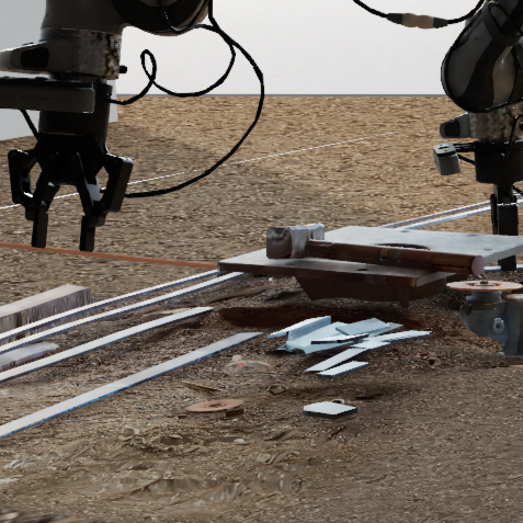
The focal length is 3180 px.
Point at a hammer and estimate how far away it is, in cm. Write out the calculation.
Position in the image: (281, 237)
Opposite edges: (266, 238), (482, 255)
Size in pixels = √((482 − 266)² + (255 − 238)²) = 217 px
Physical size ≈ 28.6 cm
Depth = focal length × physical size ÷ size in pixels = 3180 × 28.6 ÷ 217 = 419.1 cm
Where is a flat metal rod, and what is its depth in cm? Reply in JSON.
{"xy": [184, 315], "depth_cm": 418.2}
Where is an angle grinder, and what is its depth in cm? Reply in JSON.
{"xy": [514, 325], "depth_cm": 383.1}
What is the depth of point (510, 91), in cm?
431.0
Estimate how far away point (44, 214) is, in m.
3.42
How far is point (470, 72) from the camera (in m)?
4.28
